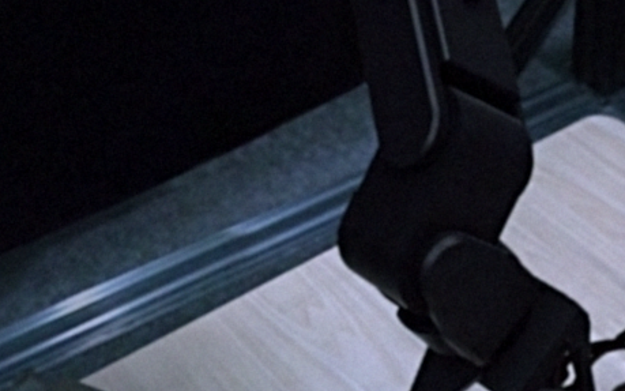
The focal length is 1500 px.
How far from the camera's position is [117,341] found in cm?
206.6

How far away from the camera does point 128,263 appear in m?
2.183

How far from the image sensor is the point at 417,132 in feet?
2.484

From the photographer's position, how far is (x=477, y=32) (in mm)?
808

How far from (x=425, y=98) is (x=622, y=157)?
54.9cm

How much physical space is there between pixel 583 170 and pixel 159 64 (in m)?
0.846

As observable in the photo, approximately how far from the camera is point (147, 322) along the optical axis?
2079mm

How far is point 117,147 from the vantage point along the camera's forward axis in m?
2.024

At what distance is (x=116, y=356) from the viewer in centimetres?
204.5

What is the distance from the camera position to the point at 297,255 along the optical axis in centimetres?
216.4

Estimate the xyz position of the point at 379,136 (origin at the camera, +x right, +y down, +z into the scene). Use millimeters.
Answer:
(35, -30, 778)

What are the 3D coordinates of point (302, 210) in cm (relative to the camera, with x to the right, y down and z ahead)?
(-1.3, 2.2, 218.7)

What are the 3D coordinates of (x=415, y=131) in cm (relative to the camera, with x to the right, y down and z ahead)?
(5.2, -3.2, 75.8)

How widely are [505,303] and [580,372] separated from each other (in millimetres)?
108

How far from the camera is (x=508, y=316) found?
0.799 m
